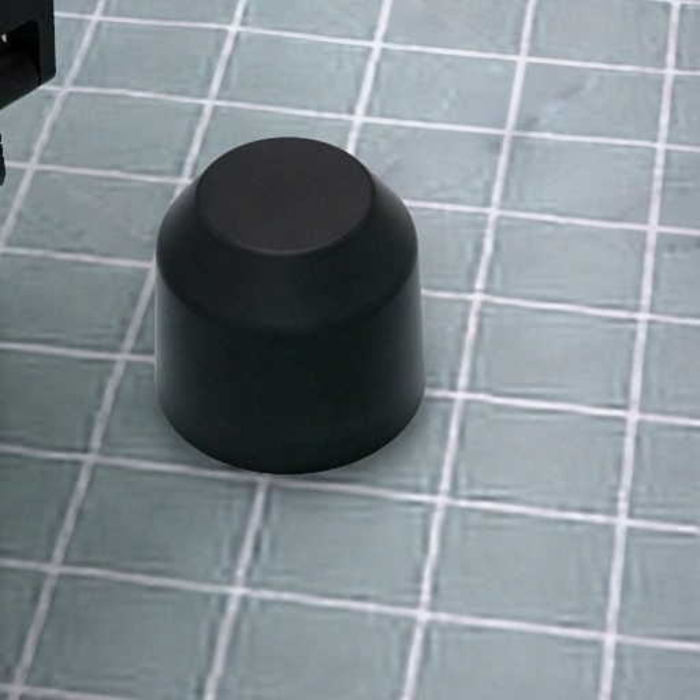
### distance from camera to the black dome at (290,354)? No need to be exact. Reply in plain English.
The camera depth at the black dome at (290,354) is 0.59 metres.

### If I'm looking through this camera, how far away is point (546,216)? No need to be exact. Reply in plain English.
The camera sees point (546,216) at a depth of 0.69 metres.

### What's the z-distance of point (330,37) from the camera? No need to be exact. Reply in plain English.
The camera is separated from point (330,37) by 0.75 metres.

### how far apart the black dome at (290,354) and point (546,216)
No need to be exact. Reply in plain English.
A straight line from the black dome at (290,354) to point (546,216) would be 0.13 metres long.

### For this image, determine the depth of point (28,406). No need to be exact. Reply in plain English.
In this image, the depth of point (28,406) is roughly 0.63 metres.

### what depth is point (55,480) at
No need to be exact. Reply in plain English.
Looking through the camera, point (55,480) is about 0.61 metres away.

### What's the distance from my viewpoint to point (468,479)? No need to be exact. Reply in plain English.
The distance between the camera and point (468,479) comes out to 0.61 metres.

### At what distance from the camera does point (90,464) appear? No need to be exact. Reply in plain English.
Looking through the camera, point (90,464) is about 0.62 metres away.

